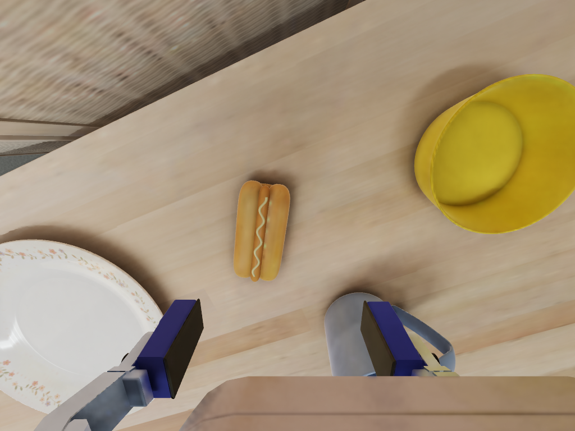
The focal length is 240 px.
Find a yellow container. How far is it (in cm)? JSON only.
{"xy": [461, 155], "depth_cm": 22.9}
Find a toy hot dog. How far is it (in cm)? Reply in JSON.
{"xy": [261, 254], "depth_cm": 24.0}
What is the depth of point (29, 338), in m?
0.307
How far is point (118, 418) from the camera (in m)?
0.083
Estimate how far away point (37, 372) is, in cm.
31.6
